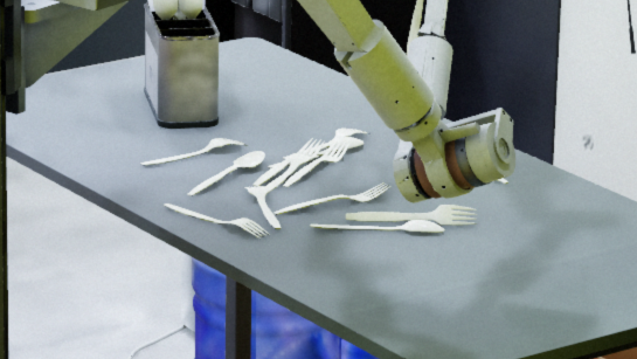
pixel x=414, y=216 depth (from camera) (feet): 14.1
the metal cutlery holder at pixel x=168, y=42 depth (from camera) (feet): 15.1
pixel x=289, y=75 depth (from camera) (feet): 16.0
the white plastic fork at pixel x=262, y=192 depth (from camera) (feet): 14.4
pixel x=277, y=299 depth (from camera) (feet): 13.4
